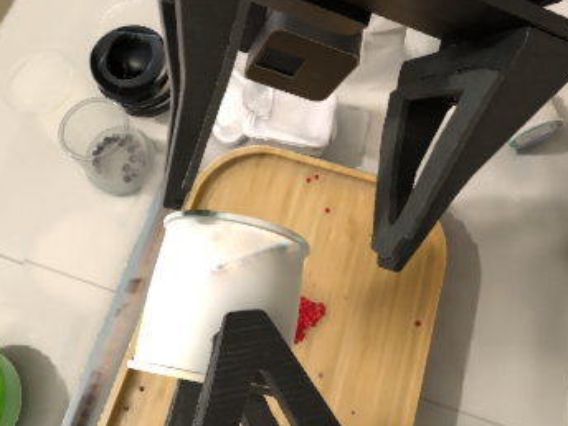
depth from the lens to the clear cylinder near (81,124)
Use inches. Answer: 18.7 in
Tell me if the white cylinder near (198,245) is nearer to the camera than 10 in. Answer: yep
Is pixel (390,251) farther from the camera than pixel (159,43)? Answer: nope
